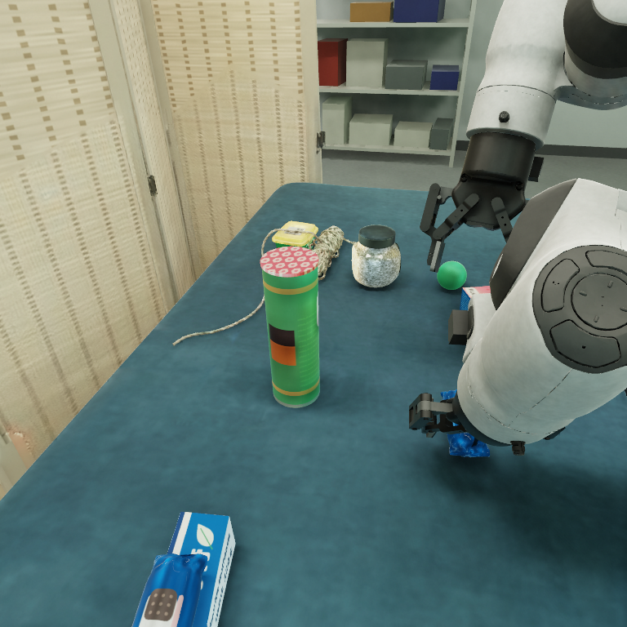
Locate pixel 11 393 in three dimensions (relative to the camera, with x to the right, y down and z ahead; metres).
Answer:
(-0.593, 0.156, 0.944)

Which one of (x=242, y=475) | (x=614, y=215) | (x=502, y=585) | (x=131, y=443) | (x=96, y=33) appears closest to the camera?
(x=614, y=215)

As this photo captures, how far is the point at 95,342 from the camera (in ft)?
3.477

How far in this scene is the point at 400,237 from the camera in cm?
106.1

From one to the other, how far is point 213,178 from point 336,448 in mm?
1110

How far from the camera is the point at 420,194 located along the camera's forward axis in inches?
49.97

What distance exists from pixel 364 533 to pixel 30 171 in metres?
0.798

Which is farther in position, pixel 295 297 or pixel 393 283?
pixel 393 283

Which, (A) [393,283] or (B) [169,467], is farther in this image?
(A) [393,283]

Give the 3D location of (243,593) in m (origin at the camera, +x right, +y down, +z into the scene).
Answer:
(-0.065, 0.260, 0.447)

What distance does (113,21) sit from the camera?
864mm

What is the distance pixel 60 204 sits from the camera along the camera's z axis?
0.897 m

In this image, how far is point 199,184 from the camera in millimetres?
1498

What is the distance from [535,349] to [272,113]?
121.1cm

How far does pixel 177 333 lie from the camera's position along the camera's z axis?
2.570ft

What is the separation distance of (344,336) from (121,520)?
405 millimetres

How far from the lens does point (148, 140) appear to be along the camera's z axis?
1.095 meters
